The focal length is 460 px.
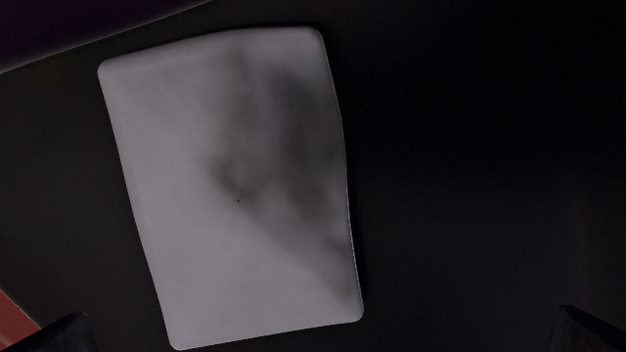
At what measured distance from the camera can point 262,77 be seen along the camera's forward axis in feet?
0.612

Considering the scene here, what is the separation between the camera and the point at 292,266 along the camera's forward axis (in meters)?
0.206

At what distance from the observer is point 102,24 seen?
0.561 ft

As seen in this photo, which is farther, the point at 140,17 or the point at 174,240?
the point at 174,240

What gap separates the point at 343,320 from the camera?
213 mm

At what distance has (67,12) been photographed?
0.162m

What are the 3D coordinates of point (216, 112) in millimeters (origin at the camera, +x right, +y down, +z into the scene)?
(-40, -26, 189)

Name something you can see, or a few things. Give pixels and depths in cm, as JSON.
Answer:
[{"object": "rectangular slab", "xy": [264, 159], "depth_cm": 19.4}]

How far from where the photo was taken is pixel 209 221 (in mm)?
200

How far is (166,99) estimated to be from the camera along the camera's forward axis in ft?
0.612

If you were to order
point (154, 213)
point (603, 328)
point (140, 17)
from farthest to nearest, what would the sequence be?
point (154, 213)
point (140, 17)
point (603, 328)

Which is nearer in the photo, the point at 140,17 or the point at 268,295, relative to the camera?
the point at 140,17

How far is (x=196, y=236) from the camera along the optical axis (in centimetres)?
20.1

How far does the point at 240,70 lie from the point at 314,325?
12.0 centimetres

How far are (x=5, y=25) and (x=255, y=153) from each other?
98 mm

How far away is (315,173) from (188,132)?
56mm

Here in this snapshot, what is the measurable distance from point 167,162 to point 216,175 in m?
0.021

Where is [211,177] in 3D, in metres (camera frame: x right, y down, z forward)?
(-0.043, 0.001, 0.195)
